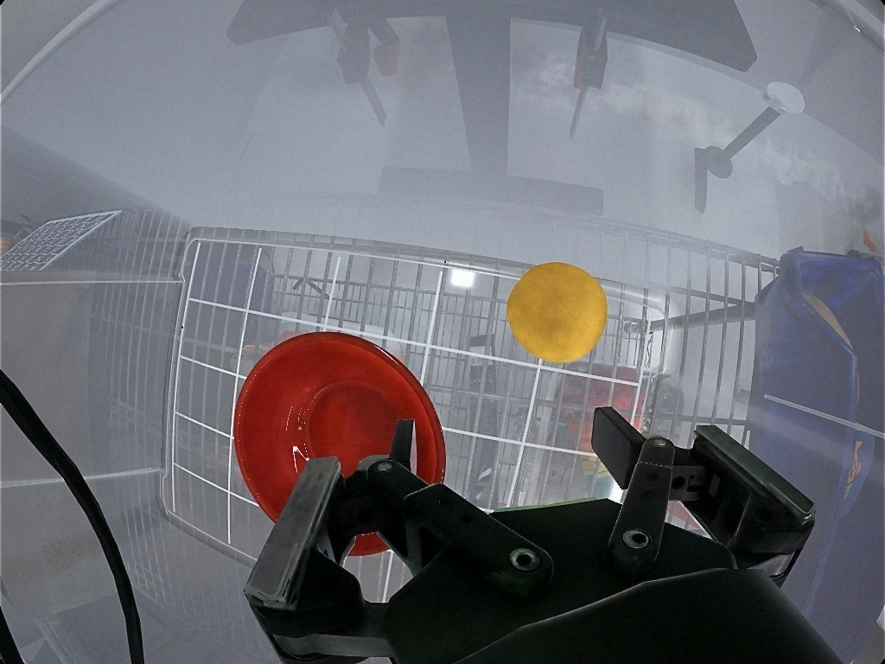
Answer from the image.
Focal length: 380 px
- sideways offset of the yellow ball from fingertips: Right by 3.1 centimeters
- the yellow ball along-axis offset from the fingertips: 5.7 centimeters
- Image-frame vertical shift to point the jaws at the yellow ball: Up
